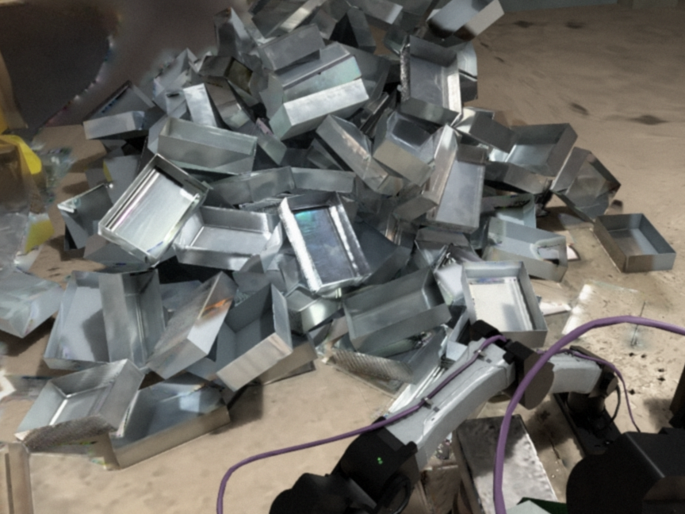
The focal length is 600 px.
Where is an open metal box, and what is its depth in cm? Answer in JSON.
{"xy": [68, 407], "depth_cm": 116.8}
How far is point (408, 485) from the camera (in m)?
0.665
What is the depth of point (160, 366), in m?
1.139
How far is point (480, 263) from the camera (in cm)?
125.0
